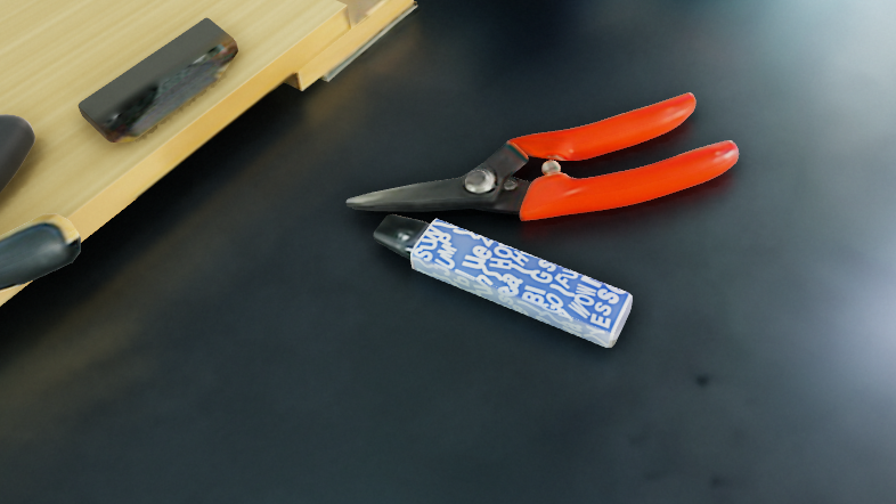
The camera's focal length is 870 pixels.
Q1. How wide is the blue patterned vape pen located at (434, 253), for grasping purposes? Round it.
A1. 1 inch

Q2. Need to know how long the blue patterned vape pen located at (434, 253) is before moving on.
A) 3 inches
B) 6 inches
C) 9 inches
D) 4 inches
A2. D

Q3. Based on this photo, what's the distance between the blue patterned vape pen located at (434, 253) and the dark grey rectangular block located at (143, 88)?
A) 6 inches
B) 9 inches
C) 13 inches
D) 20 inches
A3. A

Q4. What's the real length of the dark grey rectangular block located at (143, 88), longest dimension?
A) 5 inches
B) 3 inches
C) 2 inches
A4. B

